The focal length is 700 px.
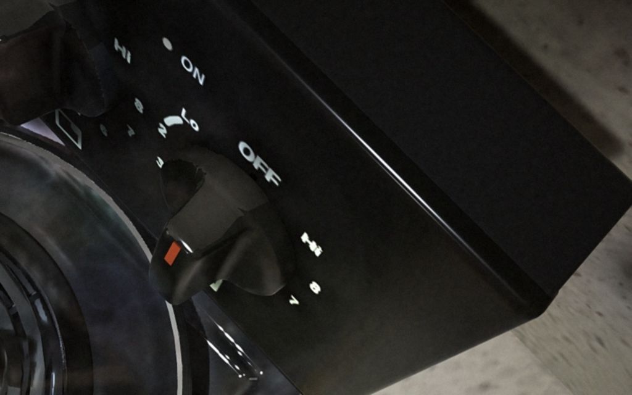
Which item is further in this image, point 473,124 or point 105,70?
point 105,70

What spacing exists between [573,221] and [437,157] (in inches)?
1.22

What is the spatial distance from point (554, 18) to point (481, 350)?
290 millimetres

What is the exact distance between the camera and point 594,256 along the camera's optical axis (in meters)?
0.324

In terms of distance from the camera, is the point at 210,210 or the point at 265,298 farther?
the point at 265,298

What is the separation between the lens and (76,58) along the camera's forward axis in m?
0.196

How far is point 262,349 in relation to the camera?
0.258 meters

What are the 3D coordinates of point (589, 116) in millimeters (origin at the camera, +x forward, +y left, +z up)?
(256, -100, 29)

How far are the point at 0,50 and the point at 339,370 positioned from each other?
134 millimetres

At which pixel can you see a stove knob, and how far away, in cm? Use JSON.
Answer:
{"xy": [253, 247], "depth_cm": 18.7}

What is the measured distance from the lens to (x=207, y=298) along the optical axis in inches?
16.09

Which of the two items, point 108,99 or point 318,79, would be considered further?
point 108,99

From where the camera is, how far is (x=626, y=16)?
0.691 feet

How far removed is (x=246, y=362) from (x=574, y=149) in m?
0.291

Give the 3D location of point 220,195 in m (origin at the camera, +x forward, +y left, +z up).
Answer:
(0.181, 0.025, 0.000)

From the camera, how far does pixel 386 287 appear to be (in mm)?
170

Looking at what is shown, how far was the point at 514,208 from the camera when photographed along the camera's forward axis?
14.4 centimetres

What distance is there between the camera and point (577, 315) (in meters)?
0.381
